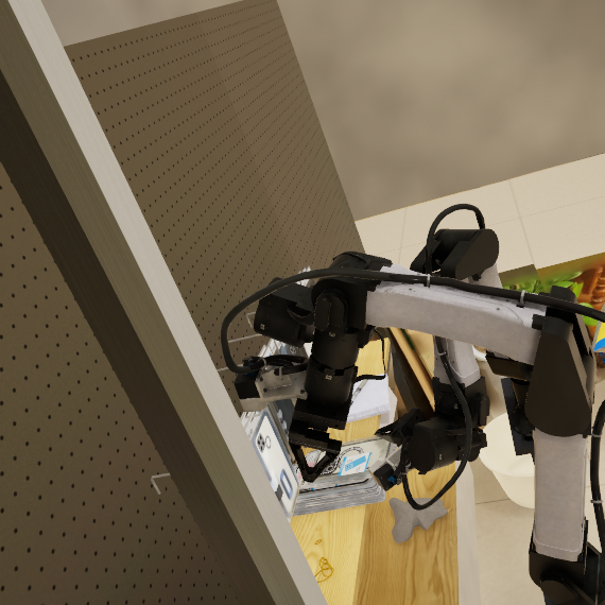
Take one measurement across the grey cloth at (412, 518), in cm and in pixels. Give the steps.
Physical span ≈ 10.6 cm
Opposite edges: (394, 520), (442, 516)
Apparent span = √((442 − 394)² + (520 − 516)²) = 48 px
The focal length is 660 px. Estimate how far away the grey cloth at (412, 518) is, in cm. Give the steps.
Distance = focal length × physical span ÷ apparent span = 660 × 10.6 ÷ 48 = 145.8 cm
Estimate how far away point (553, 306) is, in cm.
65.5
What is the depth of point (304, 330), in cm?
78.1
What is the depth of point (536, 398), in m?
0.66
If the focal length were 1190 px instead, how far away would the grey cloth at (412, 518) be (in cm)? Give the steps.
Distance = focal length × physical span ÷ apparent span = 1190 × 10.6 ÷ 48 = 262.8 cm
